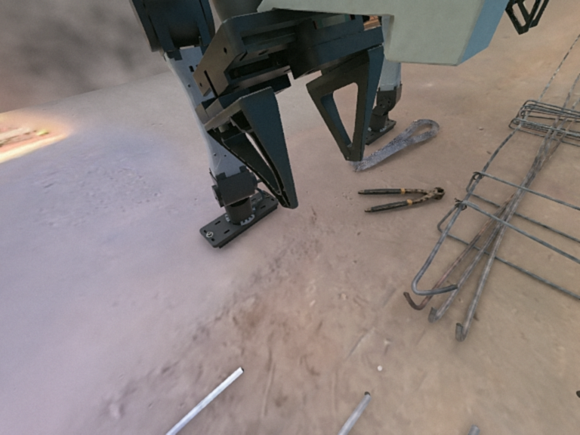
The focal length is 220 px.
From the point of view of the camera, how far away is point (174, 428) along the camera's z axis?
290 mm

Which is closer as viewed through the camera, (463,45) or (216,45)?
(463,45)

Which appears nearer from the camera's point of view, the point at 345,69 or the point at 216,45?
the point at 216,45

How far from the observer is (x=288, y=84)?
158mm

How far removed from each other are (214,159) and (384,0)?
0.360 meters

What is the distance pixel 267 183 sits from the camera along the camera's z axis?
0.523 ft

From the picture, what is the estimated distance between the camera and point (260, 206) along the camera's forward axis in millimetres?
562

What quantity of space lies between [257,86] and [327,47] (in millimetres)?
50

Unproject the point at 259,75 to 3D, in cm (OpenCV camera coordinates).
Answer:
(-1.7, -7.8, 12.2)

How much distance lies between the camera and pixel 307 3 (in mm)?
88

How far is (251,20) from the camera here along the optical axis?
9.4cm

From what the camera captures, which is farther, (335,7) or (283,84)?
(283,84)

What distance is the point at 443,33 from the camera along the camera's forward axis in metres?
0.069

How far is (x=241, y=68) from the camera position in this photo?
13.8 centimetres

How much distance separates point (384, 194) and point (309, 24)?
0.559 metres

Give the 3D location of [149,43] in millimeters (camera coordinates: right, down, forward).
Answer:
(-184, -228, 288)

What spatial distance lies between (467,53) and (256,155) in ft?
0.379
